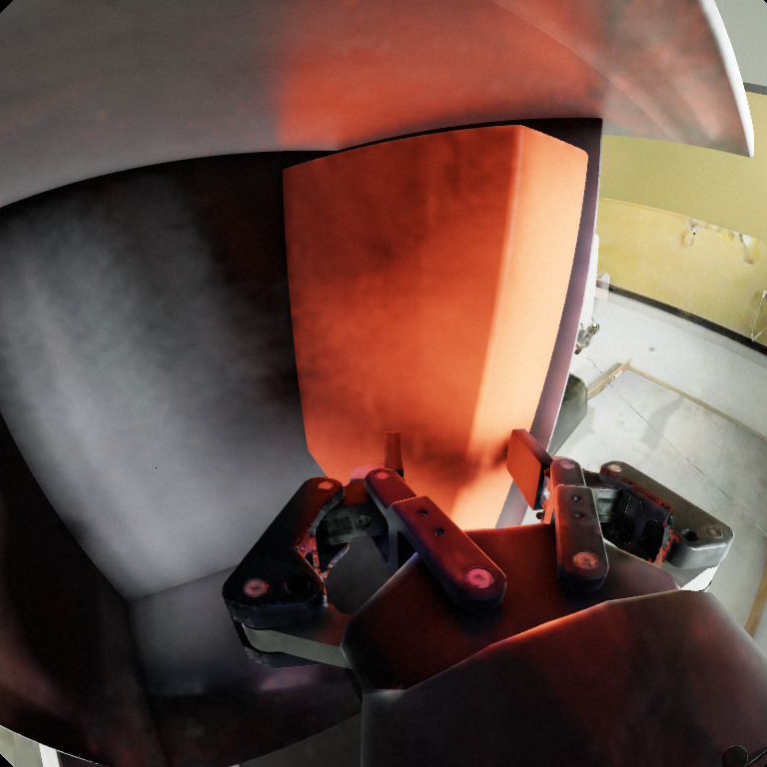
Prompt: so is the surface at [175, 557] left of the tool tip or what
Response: Yep

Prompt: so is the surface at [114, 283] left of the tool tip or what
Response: Yep

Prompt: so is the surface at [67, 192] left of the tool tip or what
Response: Yep

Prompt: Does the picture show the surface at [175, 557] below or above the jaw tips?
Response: Below

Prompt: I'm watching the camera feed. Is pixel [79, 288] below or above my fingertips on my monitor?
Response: Above

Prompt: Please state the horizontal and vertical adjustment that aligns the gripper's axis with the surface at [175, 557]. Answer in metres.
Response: left: 0.265, down: 0.198

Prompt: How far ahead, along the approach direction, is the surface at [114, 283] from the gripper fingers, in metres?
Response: 0.068

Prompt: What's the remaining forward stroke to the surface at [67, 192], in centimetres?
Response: 3.6

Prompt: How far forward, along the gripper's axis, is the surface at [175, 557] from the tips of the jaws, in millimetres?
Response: 115

